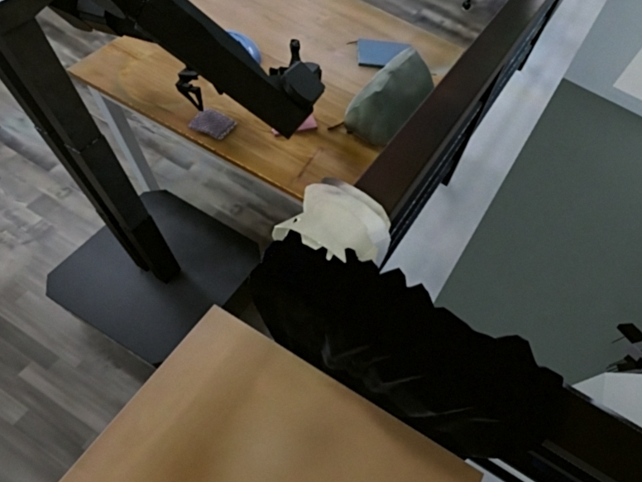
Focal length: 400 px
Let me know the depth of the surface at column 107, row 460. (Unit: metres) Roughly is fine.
0.8 meters.
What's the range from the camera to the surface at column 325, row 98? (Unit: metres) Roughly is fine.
1.5 meters.
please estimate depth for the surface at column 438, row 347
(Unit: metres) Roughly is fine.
0.7 meters.
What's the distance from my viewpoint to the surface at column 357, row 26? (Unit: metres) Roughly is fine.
1.7 meters.
